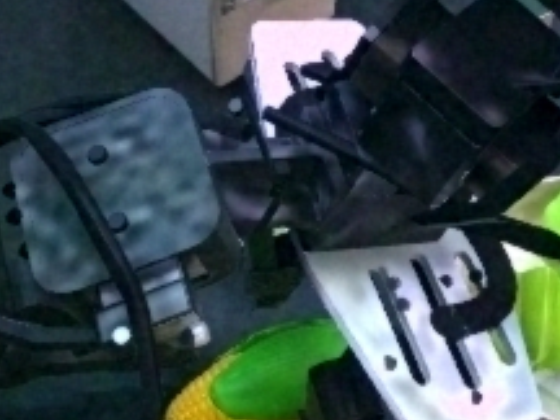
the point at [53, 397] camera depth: 0.473 meters
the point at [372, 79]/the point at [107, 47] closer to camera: the point at [372, 79]
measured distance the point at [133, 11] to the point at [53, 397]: 0.203 meters
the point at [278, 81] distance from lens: 0.364 meters
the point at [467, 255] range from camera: 0.350 meters
